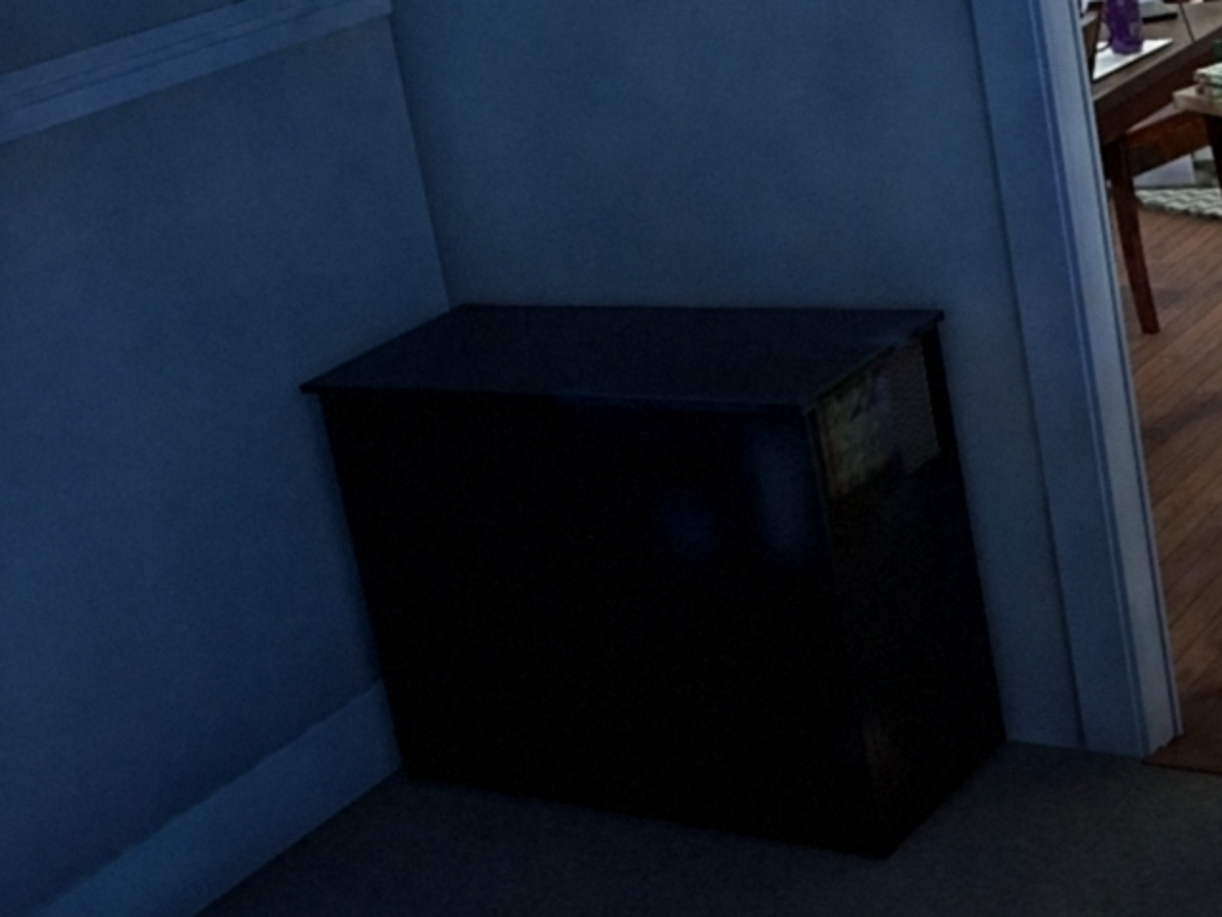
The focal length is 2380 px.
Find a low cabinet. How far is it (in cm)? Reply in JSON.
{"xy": [621, 481], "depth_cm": 327.1}
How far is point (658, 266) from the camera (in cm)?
360.1
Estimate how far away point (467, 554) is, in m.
3.483
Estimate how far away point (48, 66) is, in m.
3.206
